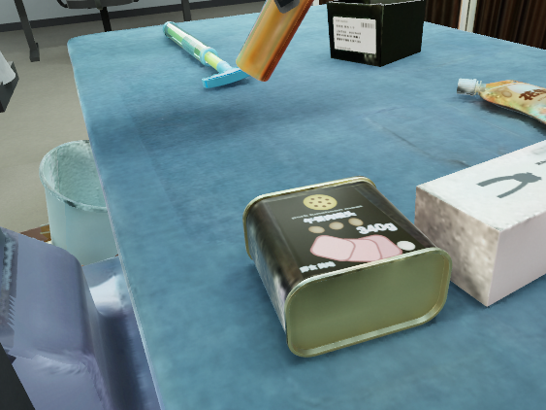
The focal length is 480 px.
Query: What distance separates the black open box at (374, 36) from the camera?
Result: 700 millimeters
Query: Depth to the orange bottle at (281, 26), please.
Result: 482 millimeters
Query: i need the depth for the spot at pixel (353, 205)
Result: 284 millimeters
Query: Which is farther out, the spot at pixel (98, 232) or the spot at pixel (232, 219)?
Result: the spot at pixel (98, 232)
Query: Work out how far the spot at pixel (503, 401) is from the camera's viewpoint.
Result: 222 millimeters
